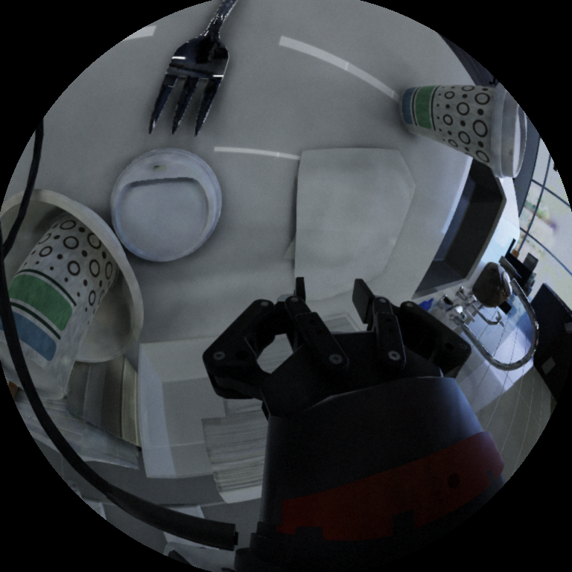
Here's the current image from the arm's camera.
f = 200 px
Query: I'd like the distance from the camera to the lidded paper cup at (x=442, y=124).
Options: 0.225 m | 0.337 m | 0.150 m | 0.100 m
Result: 0.100 m
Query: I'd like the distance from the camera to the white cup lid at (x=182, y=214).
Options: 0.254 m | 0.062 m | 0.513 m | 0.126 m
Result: 0.126 m
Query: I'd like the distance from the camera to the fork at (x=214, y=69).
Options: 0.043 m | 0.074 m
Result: 0.074 m
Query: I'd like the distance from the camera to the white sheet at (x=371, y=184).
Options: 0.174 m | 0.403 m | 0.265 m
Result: 0.174 m
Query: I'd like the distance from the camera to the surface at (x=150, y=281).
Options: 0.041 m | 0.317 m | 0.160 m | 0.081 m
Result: 0.160 m
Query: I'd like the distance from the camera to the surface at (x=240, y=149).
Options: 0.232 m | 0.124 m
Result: 0.124 m
